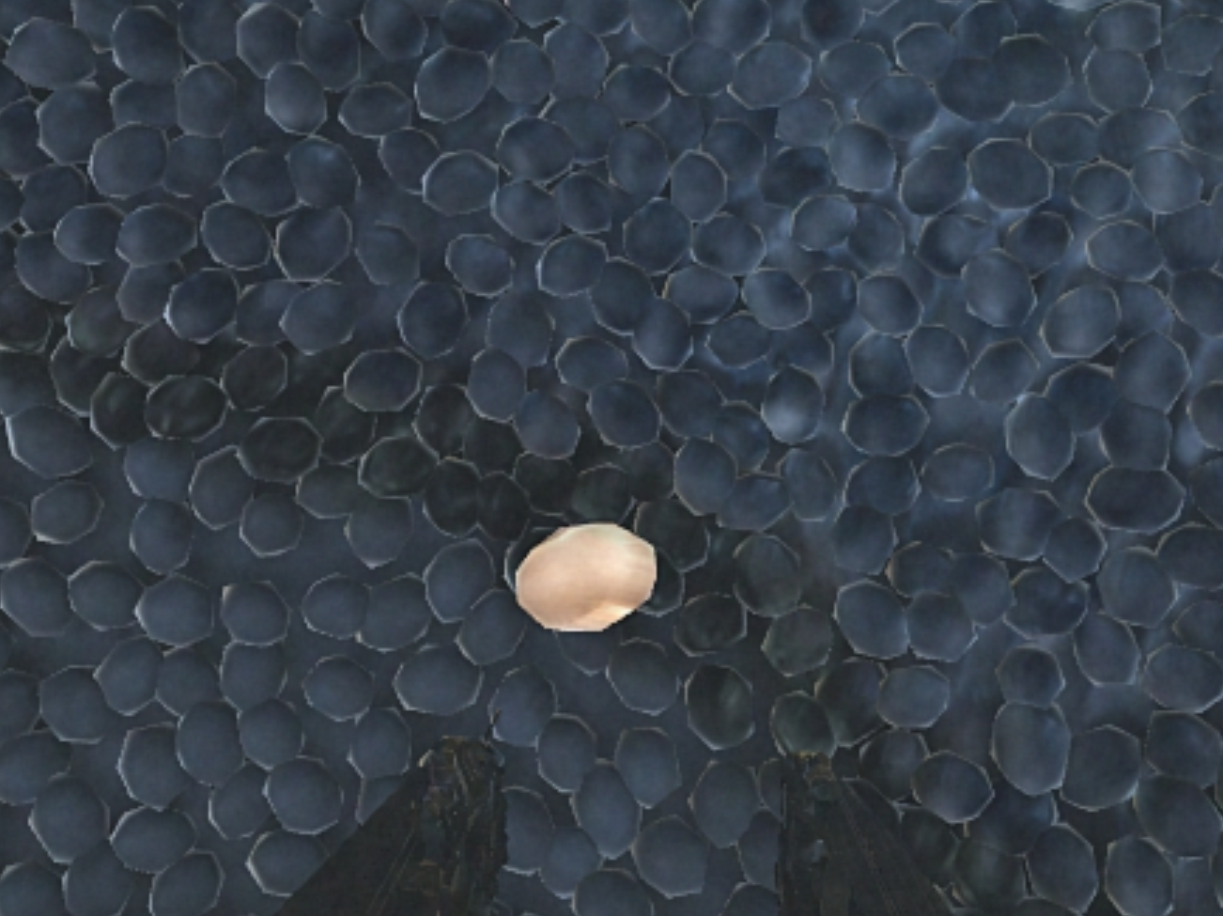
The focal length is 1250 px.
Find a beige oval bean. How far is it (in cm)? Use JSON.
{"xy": [584, 576], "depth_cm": 13.1}
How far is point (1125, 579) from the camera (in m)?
0.13
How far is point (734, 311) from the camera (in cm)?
15.3
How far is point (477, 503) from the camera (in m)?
0.14
